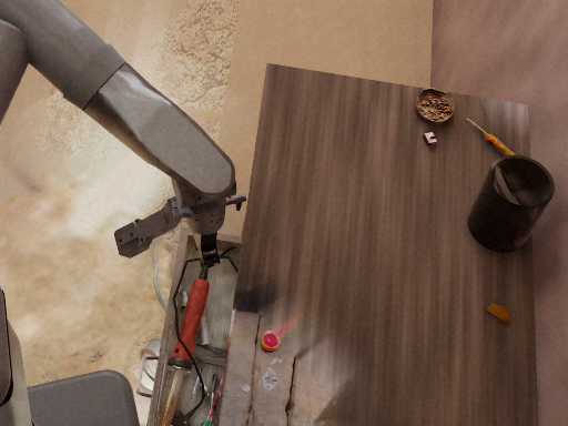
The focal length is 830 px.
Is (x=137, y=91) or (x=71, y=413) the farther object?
(x=71, y=413)

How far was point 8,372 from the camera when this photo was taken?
729 millimetres

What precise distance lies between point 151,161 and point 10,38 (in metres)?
0.23

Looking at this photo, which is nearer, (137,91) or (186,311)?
(137,91)

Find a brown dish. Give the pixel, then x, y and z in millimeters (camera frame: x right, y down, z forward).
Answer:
(436, 102), at (295, -213, 1594)

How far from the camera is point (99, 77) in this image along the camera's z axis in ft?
3.41

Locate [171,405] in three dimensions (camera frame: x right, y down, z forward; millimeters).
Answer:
(-184, 315, 1351)

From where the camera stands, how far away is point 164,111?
1.04 metres

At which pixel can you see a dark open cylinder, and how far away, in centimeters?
(513, 217), 138.2 centimeters

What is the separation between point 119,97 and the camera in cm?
104.3

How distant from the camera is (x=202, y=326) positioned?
1.43 metres

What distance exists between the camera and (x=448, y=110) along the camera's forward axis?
1.59 meters

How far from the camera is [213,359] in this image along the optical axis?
4.663 feet

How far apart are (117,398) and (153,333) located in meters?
0.30

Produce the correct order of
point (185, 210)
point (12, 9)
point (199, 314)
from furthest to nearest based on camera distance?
point (199, 314) → point (185, 210) → point (12, 9)

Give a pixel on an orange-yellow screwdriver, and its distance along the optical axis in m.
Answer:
(506, 152), 1.568 m

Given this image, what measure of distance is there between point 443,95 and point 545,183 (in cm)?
30.1

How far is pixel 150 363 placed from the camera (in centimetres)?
204.2

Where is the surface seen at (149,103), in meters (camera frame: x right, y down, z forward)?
(-0.170, -0.138, 1.043)

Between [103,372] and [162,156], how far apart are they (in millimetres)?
916
